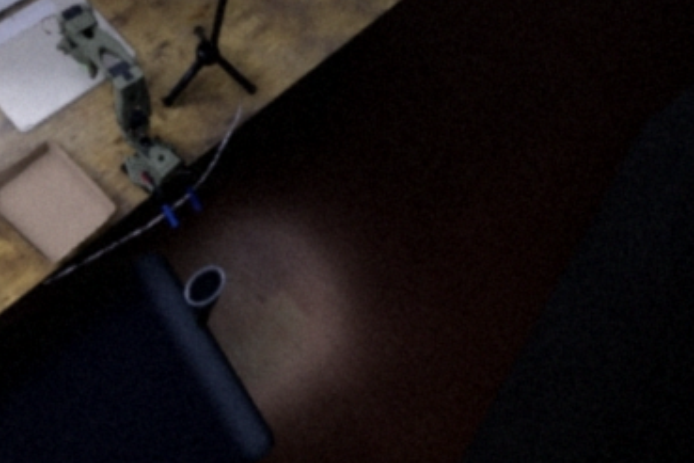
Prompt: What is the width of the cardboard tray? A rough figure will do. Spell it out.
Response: Twenty centimetres.

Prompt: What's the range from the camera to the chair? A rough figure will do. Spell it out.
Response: One hundred fifty centimetres.

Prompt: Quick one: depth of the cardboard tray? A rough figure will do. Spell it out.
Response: One hundred forty-two centimetres.

